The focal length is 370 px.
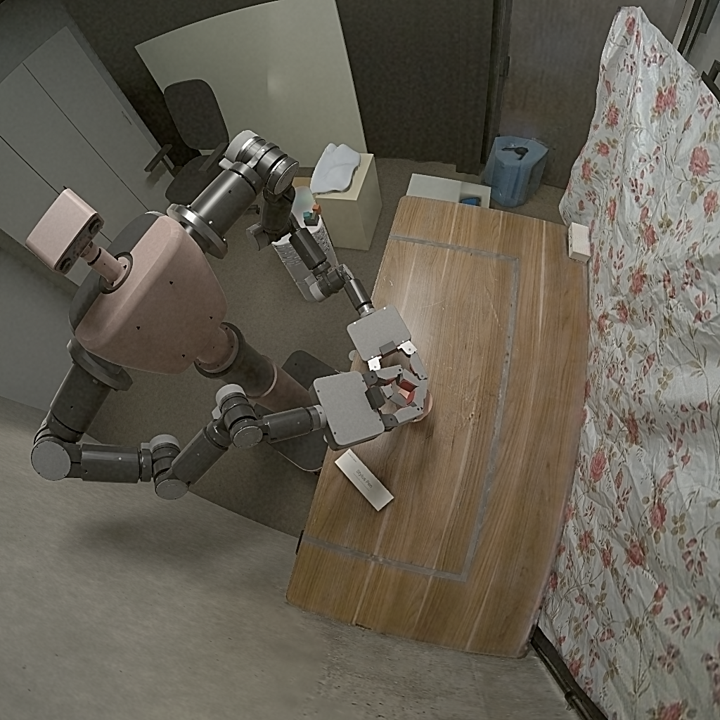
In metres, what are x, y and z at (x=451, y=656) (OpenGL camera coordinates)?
(0.257, -0.831, -0.779)

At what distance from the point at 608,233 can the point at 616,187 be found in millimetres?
135

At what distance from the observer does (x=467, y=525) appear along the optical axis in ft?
3.067

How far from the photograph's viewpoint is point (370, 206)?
7.030 feet

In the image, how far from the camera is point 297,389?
1414mm

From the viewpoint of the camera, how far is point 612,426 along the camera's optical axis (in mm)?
770

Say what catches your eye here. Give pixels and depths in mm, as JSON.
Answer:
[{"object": "white socket box", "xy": [580, 237], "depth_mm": 1113}, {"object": "blue bin", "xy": [520, 177], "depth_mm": 1979}, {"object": "long white box", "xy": [367, 482], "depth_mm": 1004}]

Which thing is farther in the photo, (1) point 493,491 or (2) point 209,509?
(2) point 209,509

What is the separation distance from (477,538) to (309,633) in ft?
1.734

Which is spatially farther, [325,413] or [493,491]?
[493,491]

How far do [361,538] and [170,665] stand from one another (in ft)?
2.071

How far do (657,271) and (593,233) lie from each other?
0.604 metres

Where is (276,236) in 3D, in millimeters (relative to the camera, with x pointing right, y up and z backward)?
(-235, 348, -983)

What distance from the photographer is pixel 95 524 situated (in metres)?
0.897

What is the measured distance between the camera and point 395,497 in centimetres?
99.4

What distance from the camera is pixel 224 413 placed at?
640 mm

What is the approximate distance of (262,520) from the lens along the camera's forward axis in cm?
185.8

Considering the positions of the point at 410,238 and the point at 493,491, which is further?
the point at 410,238
